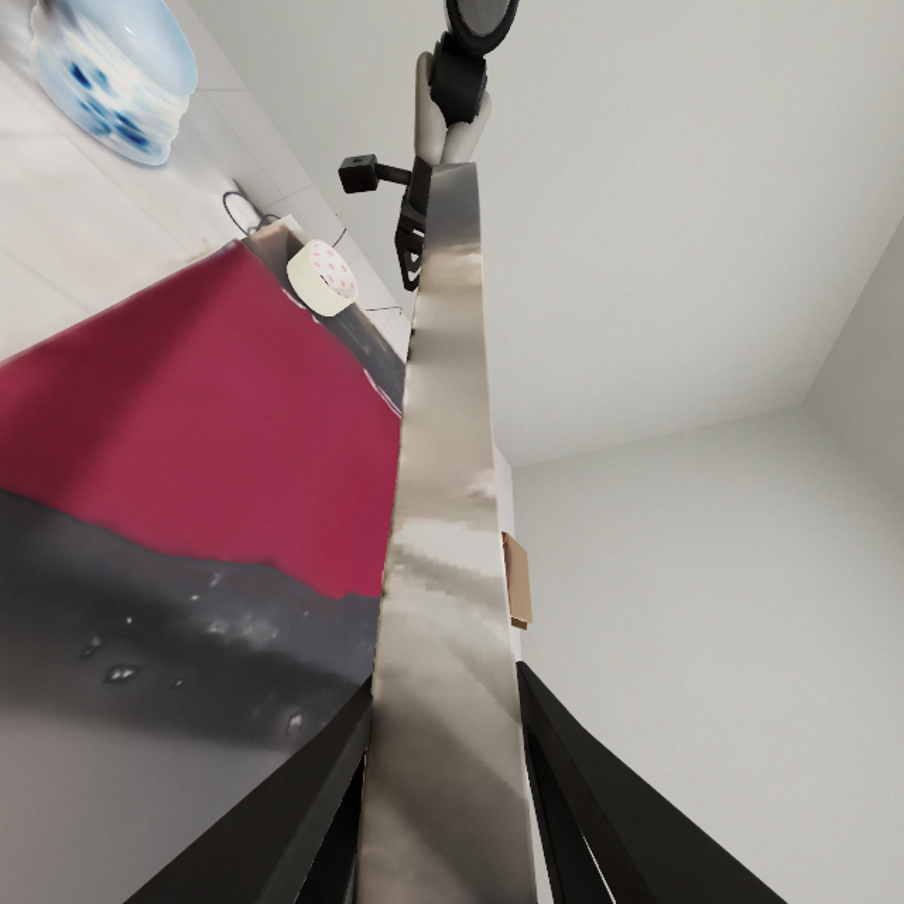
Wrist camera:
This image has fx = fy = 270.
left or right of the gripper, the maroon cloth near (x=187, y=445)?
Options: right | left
left
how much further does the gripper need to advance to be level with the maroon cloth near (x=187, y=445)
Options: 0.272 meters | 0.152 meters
0.152 meters
